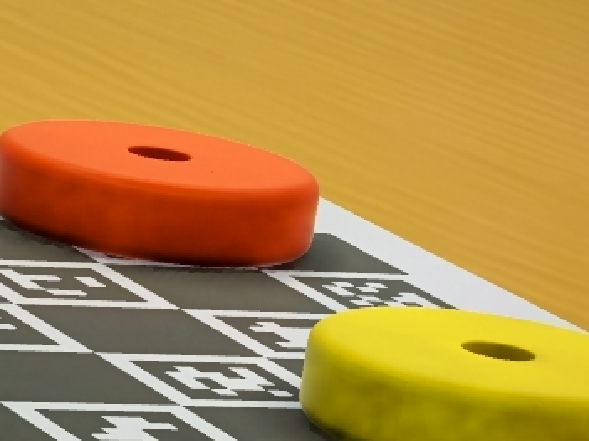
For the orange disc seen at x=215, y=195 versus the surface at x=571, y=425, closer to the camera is the surface at x=571, y=425.
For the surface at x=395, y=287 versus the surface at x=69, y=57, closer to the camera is the surface at x=395, y=287.
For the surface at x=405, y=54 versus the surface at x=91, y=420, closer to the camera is the surface at x=91, y=420.
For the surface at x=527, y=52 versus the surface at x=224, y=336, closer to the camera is the surface at x=224, y=336.
